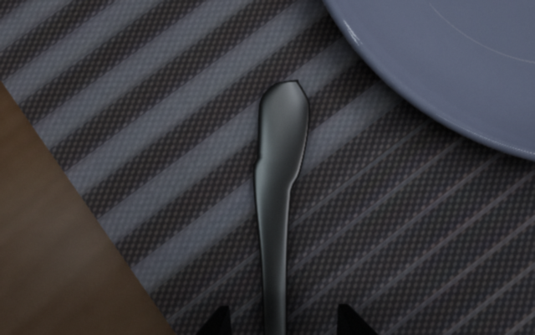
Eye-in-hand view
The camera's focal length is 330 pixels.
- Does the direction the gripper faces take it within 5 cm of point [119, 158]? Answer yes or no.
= No.
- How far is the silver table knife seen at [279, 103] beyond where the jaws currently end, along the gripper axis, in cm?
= 4.4
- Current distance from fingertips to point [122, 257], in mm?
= 66
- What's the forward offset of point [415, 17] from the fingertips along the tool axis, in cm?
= 5.5
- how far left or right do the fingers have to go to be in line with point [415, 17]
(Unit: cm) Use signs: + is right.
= +4.9
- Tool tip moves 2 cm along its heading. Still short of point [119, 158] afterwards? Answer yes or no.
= Yes.
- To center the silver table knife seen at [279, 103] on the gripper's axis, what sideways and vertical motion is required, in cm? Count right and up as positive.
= [-0.1, +6.1]
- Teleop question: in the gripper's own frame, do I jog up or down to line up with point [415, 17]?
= up
